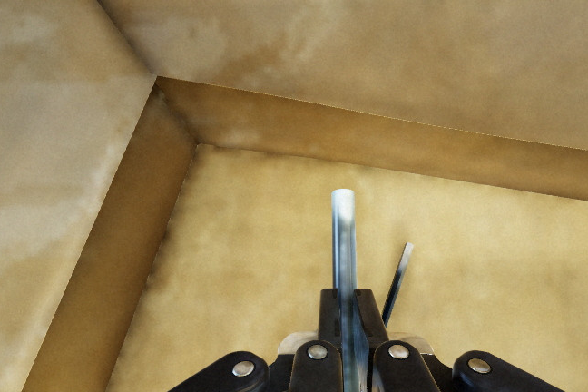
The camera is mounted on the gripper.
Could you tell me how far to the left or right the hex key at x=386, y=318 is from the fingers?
28 mm to the right
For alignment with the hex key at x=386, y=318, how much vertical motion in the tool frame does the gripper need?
37 mm down
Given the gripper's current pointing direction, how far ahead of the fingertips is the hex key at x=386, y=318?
~60 mm
